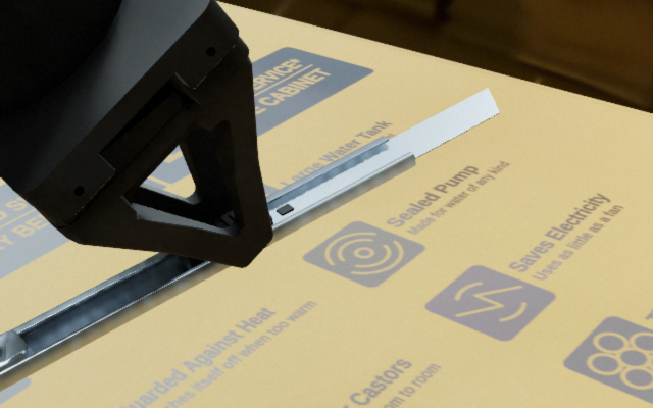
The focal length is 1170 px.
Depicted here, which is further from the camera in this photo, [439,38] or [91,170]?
[439,38]

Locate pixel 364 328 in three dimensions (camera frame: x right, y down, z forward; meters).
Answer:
(0.017, 0.055, 0.512)

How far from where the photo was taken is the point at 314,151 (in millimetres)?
660

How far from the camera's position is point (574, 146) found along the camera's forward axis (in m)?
0.652

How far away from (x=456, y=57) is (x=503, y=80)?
1026mm

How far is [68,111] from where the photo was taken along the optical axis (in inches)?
10.85

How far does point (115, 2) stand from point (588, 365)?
27.8 cm

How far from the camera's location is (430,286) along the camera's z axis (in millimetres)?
539

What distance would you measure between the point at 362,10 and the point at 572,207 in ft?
4.140

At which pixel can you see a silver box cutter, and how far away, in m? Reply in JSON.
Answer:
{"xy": [40, 345], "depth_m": 0.347}

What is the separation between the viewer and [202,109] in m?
0.305

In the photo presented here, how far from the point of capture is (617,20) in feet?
5.098

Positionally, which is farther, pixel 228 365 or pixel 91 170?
pixel 228 365

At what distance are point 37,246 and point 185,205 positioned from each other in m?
0.238

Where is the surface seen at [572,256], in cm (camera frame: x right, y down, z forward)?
(11.7, 2.5, 55.6)

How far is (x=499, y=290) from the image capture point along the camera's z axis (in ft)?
1.752

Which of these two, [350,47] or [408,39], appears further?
[408,39]

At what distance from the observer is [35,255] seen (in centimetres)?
57.6
